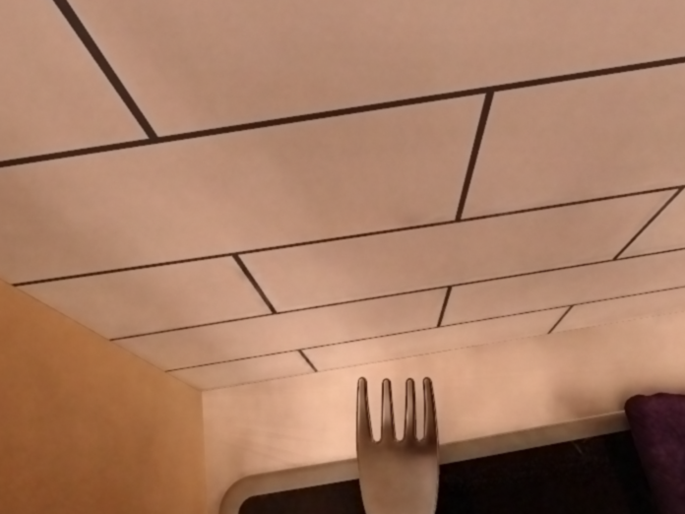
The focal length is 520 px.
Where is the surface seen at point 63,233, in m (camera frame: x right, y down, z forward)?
(-0.050, -0.004, 0.098)

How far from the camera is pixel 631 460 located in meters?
0.179

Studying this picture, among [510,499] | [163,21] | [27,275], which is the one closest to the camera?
[163,21]

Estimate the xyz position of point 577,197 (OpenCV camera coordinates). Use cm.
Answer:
(5.1, -1.2, 10.9)

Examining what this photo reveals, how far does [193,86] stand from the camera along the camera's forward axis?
0.233 feet

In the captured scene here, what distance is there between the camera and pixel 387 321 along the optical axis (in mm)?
166

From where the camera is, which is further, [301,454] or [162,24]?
[301,454]

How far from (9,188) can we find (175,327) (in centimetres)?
6.8

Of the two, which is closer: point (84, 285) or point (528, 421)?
point (84, 285)

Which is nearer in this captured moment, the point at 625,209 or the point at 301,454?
the point at 625,209

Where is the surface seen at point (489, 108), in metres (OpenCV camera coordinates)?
(0.023, -0.023, 0.081)

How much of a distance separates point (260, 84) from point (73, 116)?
0.025m

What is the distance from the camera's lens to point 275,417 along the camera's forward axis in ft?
0.673

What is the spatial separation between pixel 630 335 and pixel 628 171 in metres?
0.129

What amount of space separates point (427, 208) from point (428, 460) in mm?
85

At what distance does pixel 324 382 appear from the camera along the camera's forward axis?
0.686ft

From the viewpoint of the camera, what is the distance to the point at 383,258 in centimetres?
12.4

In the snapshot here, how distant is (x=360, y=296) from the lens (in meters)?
0.144

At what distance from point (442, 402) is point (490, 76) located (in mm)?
152

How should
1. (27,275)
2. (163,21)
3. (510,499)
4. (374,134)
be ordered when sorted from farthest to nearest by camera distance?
(510,499) > (27,275) > (374,134) > (163,21)

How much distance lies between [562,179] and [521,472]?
0.416ft

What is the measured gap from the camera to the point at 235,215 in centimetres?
9.9

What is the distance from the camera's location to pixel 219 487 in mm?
196
